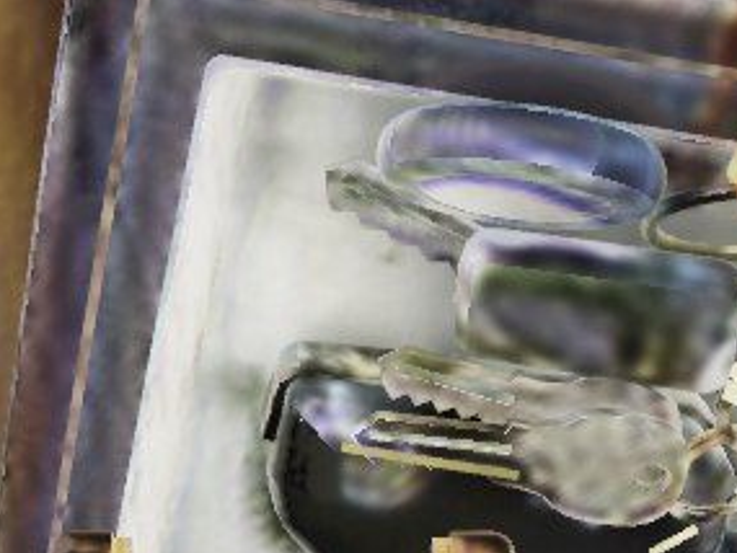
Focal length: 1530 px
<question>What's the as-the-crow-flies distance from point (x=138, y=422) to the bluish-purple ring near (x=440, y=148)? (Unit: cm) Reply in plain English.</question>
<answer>The estimated distance from the bluish-purple ring near (x=440, y=148) to point (x=138, y=422) is 6.0 centimeters.</answer>
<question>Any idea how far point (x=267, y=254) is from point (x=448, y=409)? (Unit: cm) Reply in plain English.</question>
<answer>Straight-line distance, point (x=267, y=254) to point (x=448, y=409): 3.5 centimeters.</answer>
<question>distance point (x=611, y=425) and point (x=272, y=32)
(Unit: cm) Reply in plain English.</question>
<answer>A string stretched from point (x=611, y=425) to point (x=272, y=32) would measure 7.4 centimeters.</answer>
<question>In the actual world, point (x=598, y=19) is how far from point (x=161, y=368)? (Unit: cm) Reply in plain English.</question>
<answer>Measured in 3D, the distance from point (x=598, y=19) to point (x=161, y=368) is 7.5 centimeters.</answer>
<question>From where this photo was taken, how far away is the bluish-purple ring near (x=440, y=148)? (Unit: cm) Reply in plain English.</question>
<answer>In camera coordinates, the bluish-purple ring near (x=440, y=148) has a depth of 18.9 centimeters.</answer>
